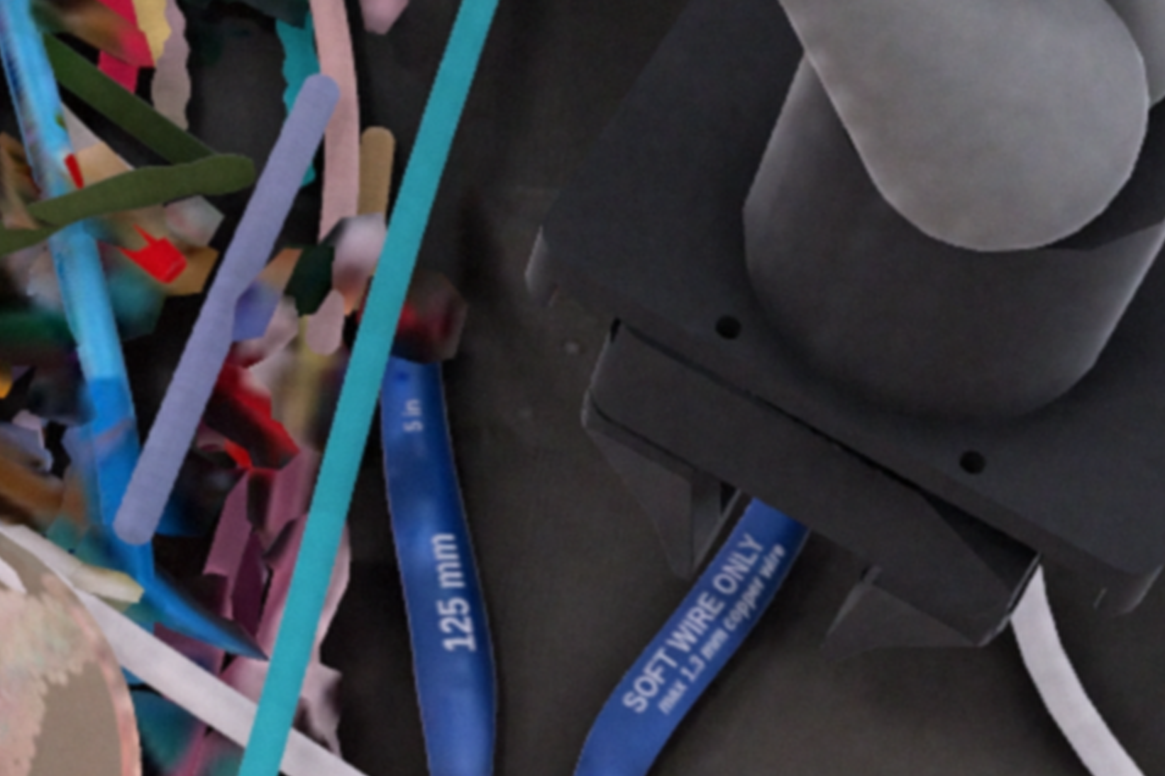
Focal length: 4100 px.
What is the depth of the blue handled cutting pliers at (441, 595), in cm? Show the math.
Actual span ≈ 1.3 cm
Edges: (405, 600), (480, 590)
Span in pixels = √((480 - 405)² + (600 - 590)²) = 76 px
Depth = focal length × actual span / span in pixels = 4100 × 1.3 / 76 = 70.1 cm
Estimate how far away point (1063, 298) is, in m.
0.563
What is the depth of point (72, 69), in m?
0.723
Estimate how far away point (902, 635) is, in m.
0.634
